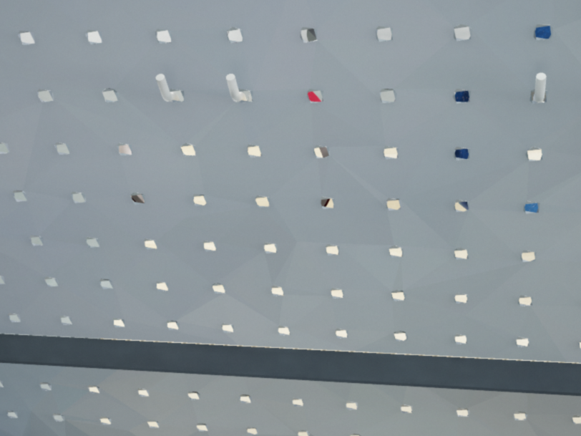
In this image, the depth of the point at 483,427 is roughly 18.8 inches.
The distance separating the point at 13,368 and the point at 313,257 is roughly 6.9 inches.
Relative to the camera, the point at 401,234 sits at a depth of 15.8 inches.
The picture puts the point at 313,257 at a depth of 16.4 inches.
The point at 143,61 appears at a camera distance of 14.3 inches.
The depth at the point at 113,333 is 18.5 inches.
